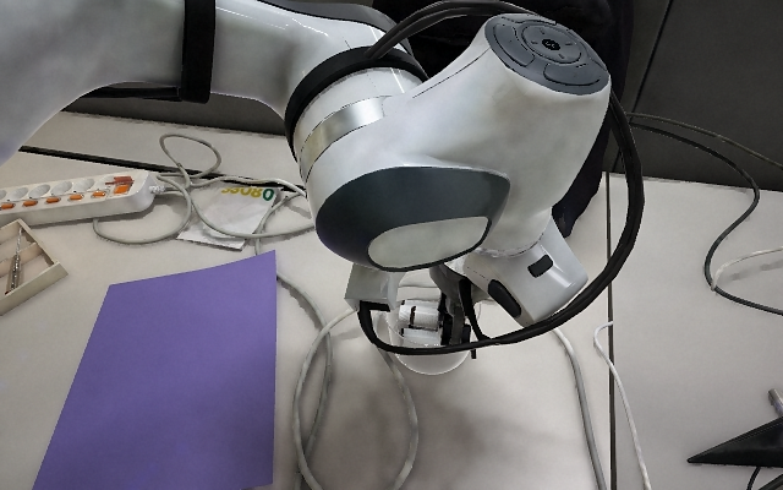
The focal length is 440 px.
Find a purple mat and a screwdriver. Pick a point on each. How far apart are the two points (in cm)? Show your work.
Purple mat: pixel (119, 423), depth ≈ 51.7 cm
Screwdriver: pixel (16, 276), depth ≈ 67.5 cm
Offset across the image ≈ 30.1 cm
Depth offset = 67.5 − 51.7 = 15.8 cm
Straight-line distance = √(offset across the image² + depth offset²) = √(30.1² + 15.8²) = 34.0 cm
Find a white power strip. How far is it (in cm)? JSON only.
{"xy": [12, 205], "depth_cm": 77.0}
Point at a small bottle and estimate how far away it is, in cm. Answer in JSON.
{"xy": [427, 316], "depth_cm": 51.4}
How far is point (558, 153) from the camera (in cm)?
23.3
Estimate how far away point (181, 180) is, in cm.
84.9
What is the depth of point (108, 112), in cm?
105.6
